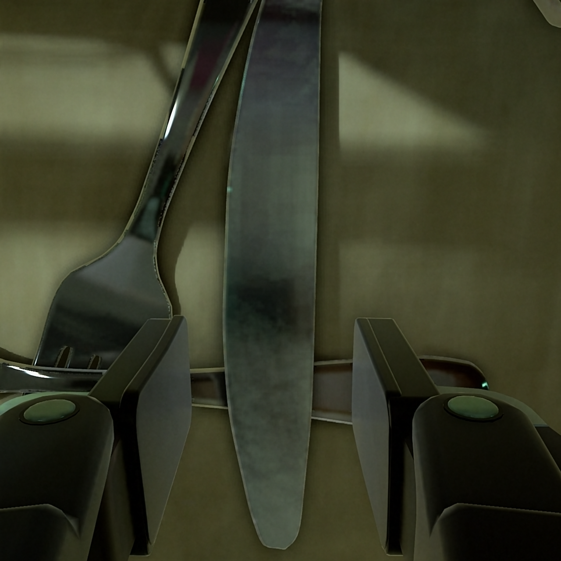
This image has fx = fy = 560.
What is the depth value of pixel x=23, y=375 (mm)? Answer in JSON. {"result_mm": 127}
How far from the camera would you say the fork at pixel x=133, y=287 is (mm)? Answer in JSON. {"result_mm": 134}
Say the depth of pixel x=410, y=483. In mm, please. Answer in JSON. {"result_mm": 62}
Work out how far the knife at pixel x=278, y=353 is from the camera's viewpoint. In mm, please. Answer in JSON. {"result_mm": 132}
